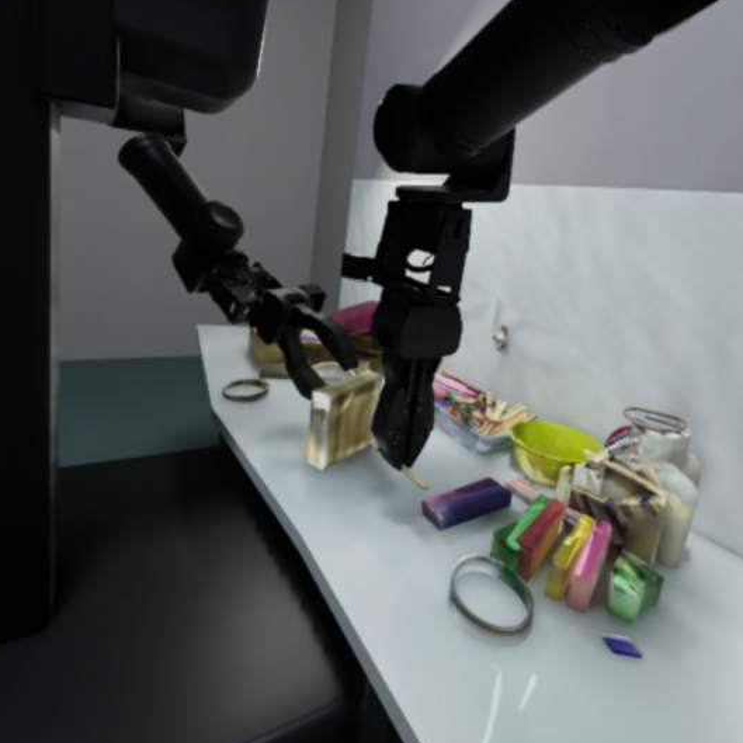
viewer distance to the grey tape roll @ (495, 632) (metres):
0.422
grip width for the grey tape roll @ (495, 632) (metres):
0.080
straight-line distance the white translucent container @ (673, 475) to the grey tape roll @ (495, 632) (metres):
0.278
